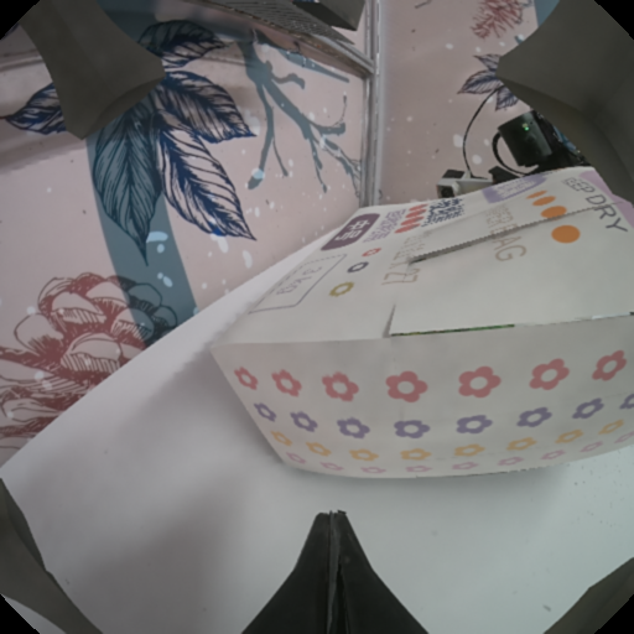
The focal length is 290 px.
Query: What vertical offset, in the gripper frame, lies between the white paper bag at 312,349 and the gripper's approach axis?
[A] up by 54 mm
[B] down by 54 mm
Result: A
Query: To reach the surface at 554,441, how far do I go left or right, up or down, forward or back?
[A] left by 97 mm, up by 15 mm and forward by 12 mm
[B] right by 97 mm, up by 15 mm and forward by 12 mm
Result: B
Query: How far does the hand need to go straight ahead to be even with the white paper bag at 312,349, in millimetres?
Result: 27 mm
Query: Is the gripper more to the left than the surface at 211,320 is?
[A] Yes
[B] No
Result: B
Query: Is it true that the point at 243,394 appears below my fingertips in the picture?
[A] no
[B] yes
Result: A
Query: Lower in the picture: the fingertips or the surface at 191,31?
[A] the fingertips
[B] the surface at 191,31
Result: A
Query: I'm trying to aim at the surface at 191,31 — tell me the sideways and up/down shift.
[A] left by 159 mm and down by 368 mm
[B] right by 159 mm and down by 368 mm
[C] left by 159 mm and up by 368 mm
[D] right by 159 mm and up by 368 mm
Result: C
